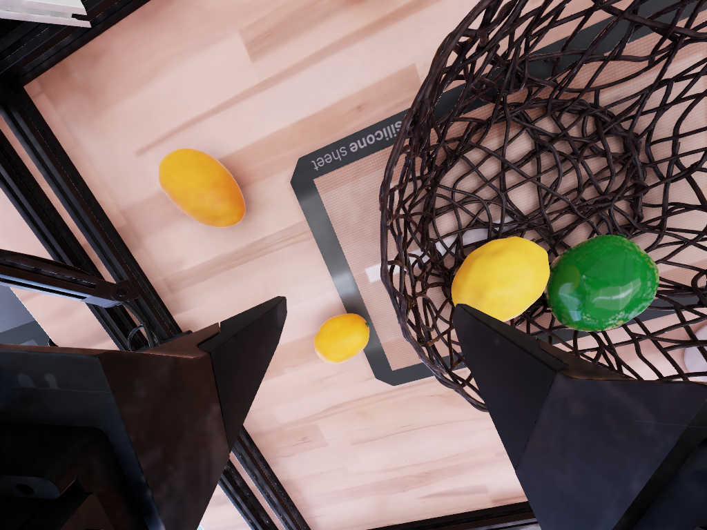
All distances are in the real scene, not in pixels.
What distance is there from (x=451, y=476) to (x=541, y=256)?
0.36 metres

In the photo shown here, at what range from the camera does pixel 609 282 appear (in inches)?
7.11

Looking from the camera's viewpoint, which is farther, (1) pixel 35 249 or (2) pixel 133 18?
(1) pixel 35 249

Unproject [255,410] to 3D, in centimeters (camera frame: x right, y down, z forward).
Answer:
(-14.3, 21.2, 33.7)

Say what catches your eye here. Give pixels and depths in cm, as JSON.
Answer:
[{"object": "yellow-orange fruit", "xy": [200, 199], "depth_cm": 20.5}, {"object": "bright yellow lemon", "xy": [515, 282], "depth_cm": 18.6}, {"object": "green fruit", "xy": [606, 275], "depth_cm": 18.2}, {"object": "dark brown wire basket", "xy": [420, 113], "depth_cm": 12.7}]

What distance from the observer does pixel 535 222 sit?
0.24 metres

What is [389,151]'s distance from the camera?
0.763ft

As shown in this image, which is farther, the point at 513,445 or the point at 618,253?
the point at 618,253

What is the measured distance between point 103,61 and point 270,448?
0.51 meters

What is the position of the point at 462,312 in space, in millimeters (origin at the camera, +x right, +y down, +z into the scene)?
(46, 20, 99)

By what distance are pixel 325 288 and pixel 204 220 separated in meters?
0.14

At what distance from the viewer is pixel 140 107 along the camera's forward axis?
24.0 cm

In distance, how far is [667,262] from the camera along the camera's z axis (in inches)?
8.26

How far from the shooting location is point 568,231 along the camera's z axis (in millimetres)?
234

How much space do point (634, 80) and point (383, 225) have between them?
27.4 cm

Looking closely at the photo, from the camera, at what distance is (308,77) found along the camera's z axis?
22.2 centimetres

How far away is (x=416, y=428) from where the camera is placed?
1.068 feet
